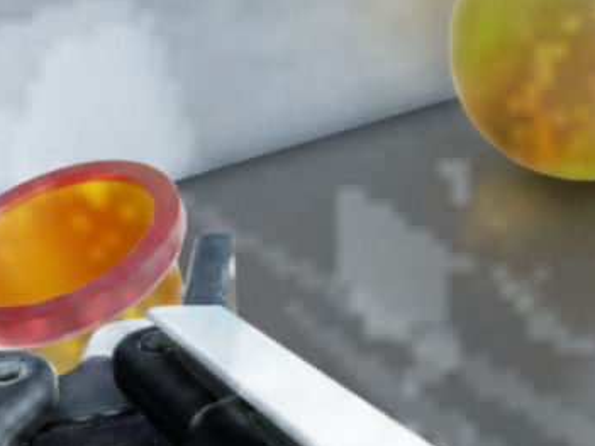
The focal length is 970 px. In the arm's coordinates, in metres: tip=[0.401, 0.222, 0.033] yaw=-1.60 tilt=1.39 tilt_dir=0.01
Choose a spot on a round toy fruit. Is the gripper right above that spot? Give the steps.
Round toy fruit: at (570, 73)
Spot straight below the gripper: (469, 439)
Error right in the image ≈ 0.036 m
Error up in the image ≈ 0.059 m
Image right, in the arm's axes = (cos(yaw), sin(yaw)) = (cos(-1.60), sin(-1.60)) = (-0.029, -1.000)
Image up, in the arm's axes = (-sin(yaw), cos(yaw)) = (1.000, -0.029)
Move = error right × image right + error up × image up = 0.036 × (-0.029, -1.000) + 0.059 × (1.000, -0.029) = (0.058, -0.038) m
New position = tip + move = (0.401, 0.222) + (0.058, -0.038) = (0.459, 0.184) m
Distance to move = √(0.058² + (-0.038)²) = 0.069 m
Lined up (within 0.02 m)? 0.069 ≥ 0.02, so no
